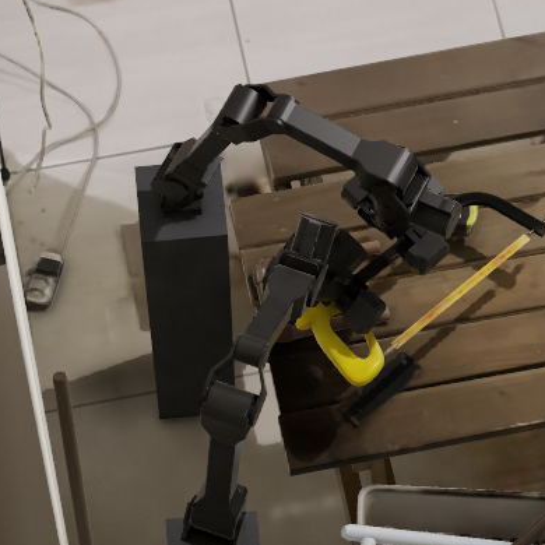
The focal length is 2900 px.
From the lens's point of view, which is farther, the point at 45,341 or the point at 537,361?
the point at 45,341

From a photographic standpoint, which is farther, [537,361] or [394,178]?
[537,361]

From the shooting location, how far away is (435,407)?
14.800 ft

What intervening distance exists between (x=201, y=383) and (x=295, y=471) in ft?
2.303

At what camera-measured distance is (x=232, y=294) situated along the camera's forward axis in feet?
17.651

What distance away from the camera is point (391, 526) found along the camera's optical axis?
4607 millimetres

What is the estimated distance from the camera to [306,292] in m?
4.226

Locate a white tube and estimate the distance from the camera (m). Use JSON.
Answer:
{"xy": [424, 542], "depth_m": 4.475}

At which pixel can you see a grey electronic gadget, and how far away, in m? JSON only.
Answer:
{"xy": [46, 288], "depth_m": 5.364}

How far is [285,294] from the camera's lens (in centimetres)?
421.6

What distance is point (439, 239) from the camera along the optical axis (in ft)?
14.389

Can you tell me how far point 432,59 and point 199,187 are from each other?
738 millimetres

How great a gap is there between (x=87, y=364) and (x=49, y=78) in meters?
0.617

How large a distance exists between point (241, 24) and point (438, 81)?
26.76 inches

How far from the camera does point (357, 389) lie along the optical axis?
4.522 m

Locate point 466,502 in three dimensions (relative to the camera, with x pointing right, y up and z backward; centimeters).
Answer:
(30.1, -35.8, -452.0)

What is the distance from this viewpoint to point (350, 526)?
4436mm

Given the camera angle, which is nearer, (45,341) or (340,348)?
(340,348)

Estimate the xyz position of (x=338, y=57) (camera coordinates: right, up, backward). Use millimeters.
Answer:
(129, 416, -5612)
